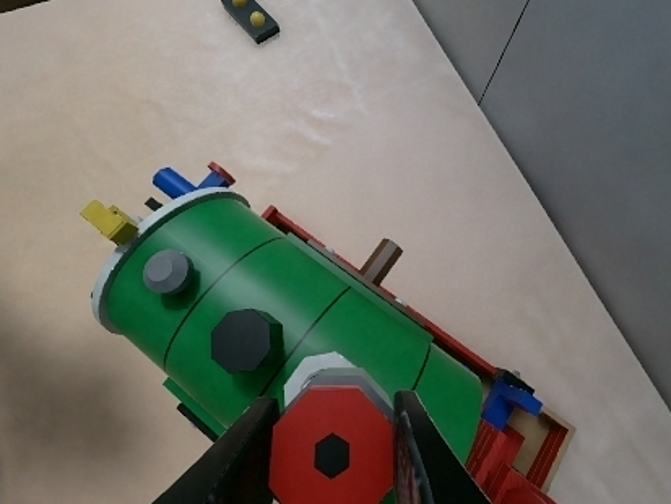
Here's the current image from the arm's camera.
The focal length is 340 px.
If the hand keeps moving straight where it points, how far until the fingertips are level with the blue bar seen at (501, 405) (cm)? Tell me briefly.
15 cm forward.

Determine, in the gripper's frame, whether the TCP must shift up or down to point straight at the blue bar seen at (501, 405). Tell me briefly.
Shift down.

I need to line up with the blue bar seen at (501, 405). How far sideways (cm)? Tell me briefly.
I'd say 11 cm right.

